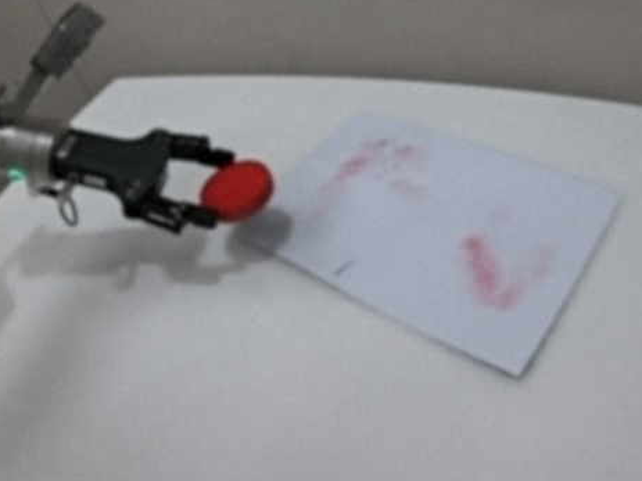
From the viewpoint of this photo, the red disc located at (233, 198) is 0.44 metres away.
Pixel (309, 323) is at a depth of 0.42 metres.
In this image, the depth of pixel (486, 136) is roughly 0.51 metres.
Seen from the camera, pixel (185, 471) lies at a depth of 0.36 metres.
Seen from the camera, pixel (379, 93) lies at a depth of 0.61 metres.
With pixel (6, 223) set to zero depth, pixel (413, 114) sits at -0.10 metres.
